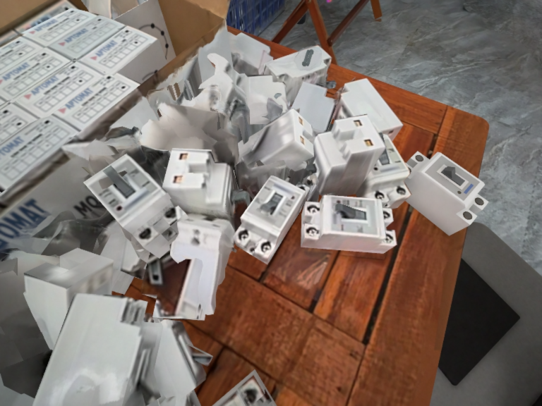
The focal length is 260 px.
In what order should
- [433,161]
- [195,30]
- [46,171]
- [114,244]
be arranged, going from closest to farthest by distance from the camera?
[46,171] → [114,244] → [433,161] → [195,30]

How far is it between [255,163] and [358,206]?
9.0 cm

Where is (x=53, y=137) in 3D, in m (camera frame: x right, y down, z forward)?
(-0.146, -0.044, 0.172)

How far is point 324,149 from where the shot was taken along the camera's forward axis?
19.6cm

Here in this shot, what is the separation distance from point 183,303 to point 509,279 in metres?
0.67

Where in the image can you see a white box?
(79, 119)

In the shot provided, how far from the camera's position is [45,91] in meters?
0.19

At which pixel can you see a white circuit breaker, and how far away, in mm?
(183,377), 152 mm

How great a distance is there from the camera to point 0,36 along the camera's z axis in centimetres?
21.8

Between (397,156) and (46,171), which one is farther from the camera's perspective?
(397,156)

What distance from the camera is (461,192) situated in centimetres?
20.5

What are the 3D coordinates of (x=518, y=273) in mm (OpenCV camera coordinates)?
(522, 150, 542)

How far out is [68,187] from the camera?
182 millimetres

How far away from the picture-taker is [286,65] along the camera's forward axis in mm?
279

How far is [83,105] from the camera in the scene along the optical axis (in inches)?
7.31

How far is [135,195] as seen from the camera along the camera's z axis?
6.32 inches

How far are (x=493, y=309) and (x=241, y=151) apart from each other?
1.946ft

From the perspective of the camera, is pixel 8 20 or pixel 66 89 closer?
pixel 66 89

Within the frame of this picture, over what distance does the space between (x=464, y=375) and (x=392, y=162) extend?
0.48 metres
